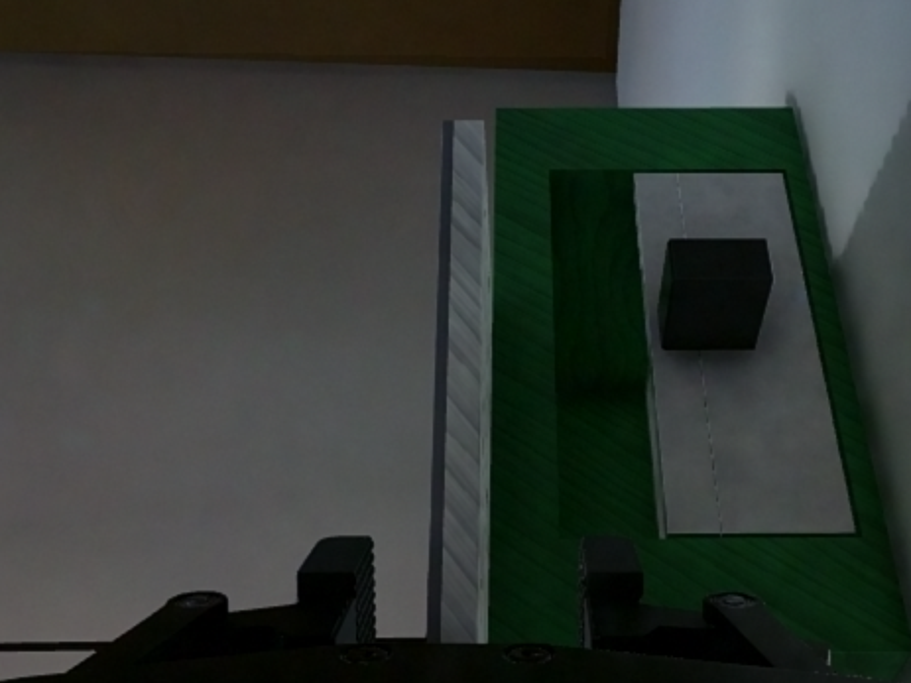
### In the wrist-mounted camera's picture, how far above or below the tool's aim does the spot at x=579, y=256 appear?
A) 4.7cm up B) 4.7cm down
A) 4.7cm up

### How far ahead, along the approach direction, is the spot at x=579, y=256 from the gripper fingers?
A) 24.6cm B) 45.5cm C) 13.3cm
C) 13.3cm

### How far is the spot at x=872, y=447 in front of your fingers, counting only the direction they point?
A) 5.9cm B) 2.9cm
A) 5.9cm

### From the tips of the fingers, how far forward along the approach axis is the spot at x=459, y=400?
0.6cm

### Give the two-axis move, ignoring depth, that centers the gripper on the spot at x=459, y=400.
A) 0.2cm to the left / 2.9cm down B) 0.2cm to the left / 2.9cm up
B) 0.2cm to the left / 2.9cm up

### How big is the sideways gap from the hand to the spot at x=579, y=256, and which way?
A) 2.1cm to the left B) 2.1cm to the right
B) 2.1cm to the right

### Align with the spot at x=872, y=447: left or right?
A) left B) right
B) right

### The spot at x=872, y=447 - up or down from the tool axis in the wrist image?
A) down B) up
B) up

